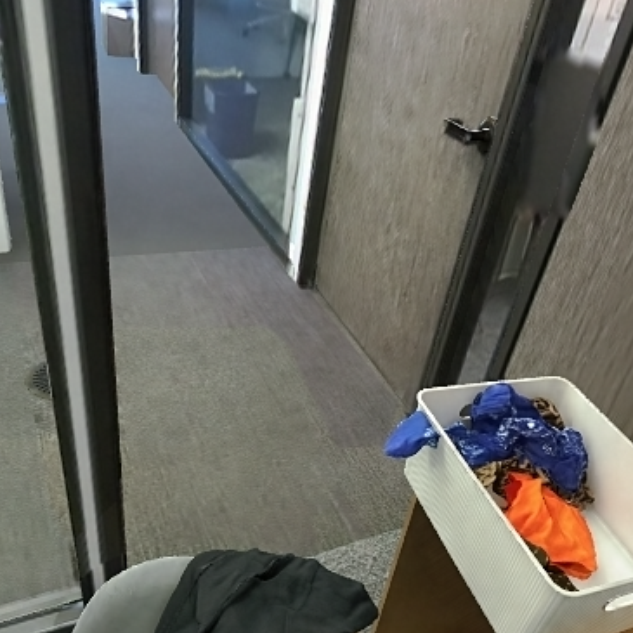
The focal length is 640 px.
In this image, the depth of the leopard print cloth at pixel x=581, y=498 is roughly 3.2 ft.
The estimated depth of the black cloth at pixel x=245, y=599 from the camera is 2.0 ft.
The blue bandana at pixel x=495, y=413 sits 3.2 ft from the camera.
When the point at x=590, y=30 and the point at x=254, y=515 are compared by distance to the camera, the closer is the point at x=590, y=30.
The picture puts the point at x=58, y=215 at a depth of 3.0 ft.
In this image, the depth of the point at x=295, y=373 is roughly 7.6 ft.
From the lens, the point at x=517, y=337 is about 4.9 ft away.
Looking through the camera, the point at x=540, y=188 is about 5.0 ft away.
